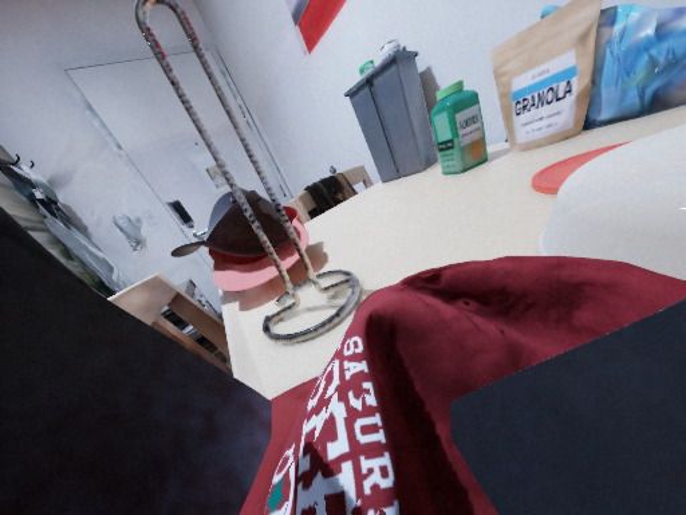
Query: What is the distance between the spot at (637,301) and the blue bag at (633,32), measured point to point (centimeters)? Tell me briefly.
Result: About 57.5 cm apart.
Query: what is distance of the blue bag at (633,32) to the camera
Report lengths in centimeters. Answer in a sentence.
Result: The camera is 34.6 cm from the blue bag at (633,32).
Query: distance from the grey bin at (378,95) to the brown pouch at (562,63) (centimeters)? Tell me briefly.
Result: roughly 47.2 cm
